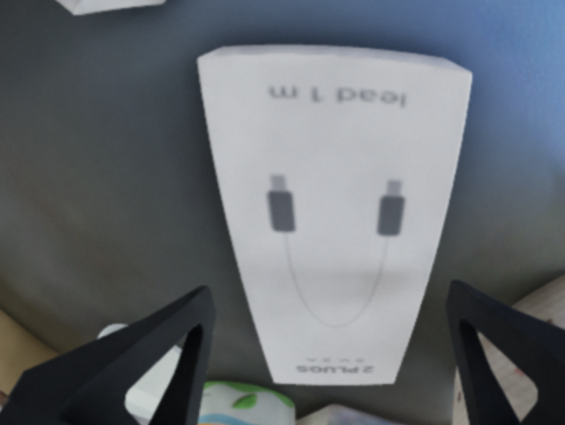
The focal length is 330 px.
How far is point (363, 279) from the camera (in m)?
0.12
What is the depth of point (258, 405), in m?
0.22
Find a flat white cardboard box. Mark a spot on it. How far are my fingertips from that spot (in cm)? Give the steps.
Where the fingertips would meet: at (330, 298), depth: about 11.7 cm
Flat white cardboard box: at (310, 264), depth: about 11.8 cm
Ahead = object depth - fingertip depth = 11.8 - 11.7 = 0.1 cm
Right of the fingertips: about -0.7 cm
Down from the fingertips: about -1.2 cm
Straight-line distance = sqrt(ahead^2 + right^2 + down^2) = sqrt(0.1^2 + (-0.7)^2 + (-1.2)^2) = 1.4 cm
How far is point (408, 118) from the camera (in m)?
0.09
